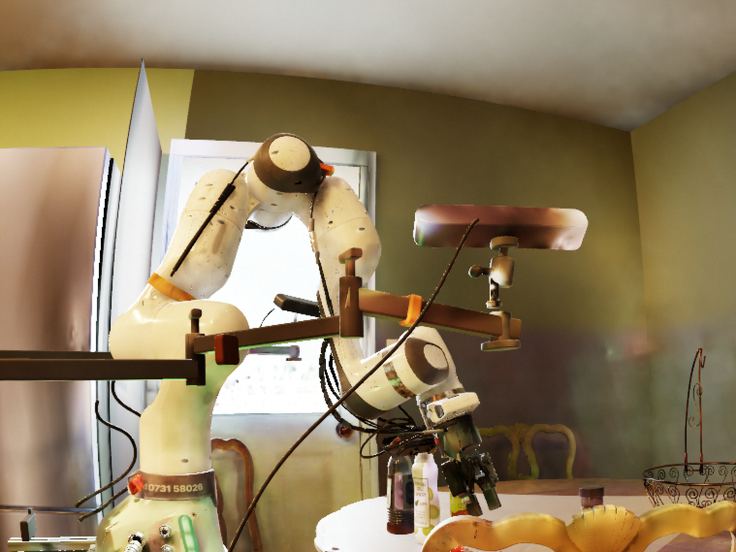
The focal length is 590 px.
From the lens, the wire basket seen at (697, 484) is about 1.0 meters away.
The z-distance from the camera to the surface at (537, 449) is 2.5 meters.
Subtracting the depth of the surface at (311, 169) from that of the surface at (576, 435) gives 1.6 meters.
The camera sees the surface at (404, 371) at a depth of 0.9 meters.
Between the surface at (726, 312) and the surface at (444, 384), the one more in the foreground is the surface at (444, 384).
